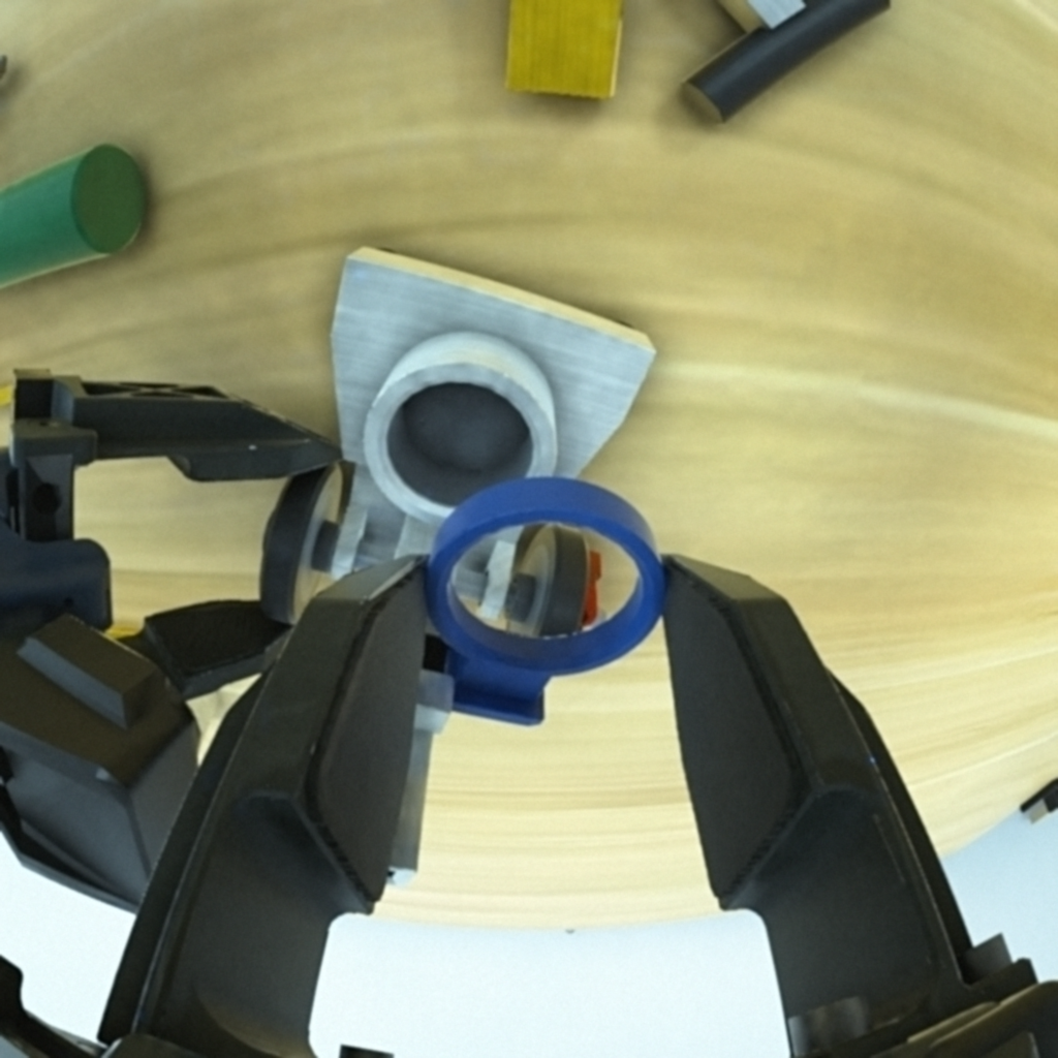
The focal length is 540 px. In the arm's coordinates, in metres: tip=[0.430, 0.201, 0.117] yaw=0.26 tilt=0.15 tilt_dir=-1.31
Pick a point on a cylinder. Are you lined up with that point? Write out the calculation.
Cylinder: at (97, 198)
Going straight down, the gripper lands at: (542, 470)
Gap right in the image ~ -0.105 m
Gap up in the image ~ 0.071 m
Image right, in the arm's axes = (cos(yaw), sin(yaw)) = (cos(0.26), sin(0.26)) = (0.966, 0.257)
Image up, in the arm's axes = (-sin(yaw), cos(yaw)) = (-0.257, 0.966)
Move = gap right * image right + gap up * image up = -0.105 * (0.966, 0.257) + 0.071 * (-0.257, 0.966) = (-0.120, 0.042) m
Target = tip + move = (0.430, 0.201) + (-0.120, 0.042) = (0.310, 0.243) m
Length of the move = sqrt((-0.120)**2 + 0.042**2) = 0.127 m
Lined up (within 0.02 m)? 0.127 >= 0.02, so no
